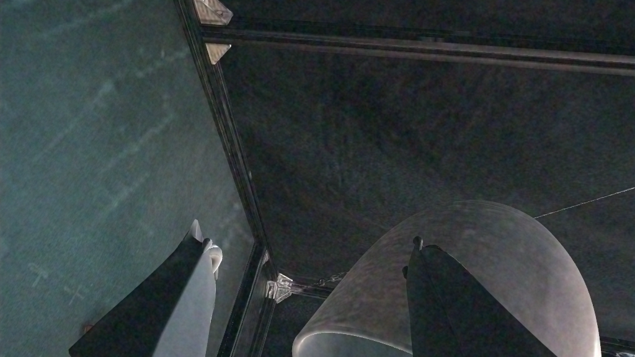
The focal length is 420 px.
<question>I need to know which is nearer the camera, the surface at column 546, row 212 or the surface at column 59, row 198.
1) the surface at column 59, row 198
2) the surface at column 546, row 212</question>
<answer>1) the surface at column 59, row 198</answer>
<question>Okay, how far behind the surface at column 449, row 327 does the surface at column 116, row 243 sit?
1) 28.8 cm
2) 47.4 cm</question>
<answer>1) 28.8 cm</answer>
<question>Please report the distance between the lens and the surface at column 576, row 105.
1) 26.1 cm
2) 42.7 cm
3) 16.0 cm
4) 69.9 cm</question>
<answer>2) 42.7 cm</answer>
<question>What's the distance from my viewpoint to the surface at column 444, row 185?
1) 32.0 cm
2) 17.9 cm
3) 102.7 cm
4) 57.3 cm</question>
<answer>4) 57.3 cm</answer>
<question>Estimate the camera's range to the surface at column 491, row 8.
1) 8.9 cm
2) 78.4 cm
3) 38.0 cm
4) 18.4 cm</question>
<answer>3) 38.0 cm</answer>
